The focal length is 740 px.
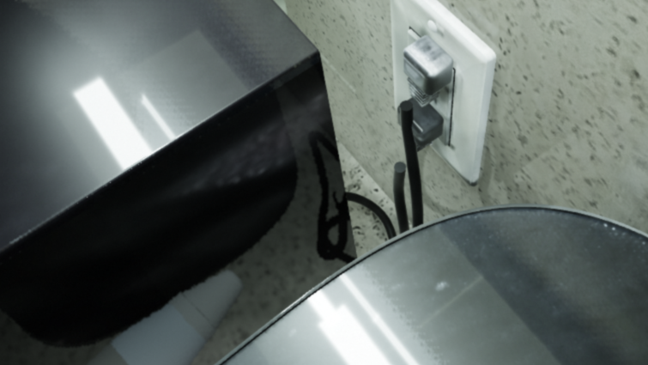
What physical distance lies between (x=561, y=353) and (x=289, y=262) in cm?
23.5

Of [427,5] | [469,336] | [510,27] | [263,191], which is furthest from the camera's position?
[263,191]

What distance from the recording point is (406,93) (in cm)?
41.3

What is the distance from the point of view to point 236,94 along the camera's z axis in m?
0.299

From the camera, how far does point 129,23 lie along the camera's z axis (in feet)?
1.064

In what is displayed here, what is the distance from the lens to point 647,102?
0.248 metres

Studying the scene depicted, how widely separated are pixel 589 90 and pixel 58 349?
0.260 meters

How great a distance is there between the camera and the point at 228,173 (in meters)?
0.329

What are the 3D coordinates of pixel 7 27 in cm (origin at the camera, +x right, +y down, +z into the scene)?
(-14.2, -7.0, 33.2)

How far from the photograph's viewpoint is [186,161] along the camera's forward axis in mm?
305

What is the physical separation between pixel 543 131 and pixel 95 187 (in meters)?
0.187

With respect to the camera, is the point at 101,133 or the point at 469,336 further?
the point at 101,133

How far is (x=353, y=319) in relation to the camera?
22.9cm

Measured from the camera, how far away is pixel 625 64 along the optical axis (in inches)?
9.74

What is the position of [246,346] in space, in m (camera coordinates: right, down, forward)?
(-0.024, 0.051, 0.230)

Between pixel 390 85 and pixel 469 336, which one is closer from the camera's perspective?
pixel 469 336

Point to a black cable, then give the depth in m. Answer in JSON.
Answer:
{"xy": [397, 167], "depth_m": 0.406}
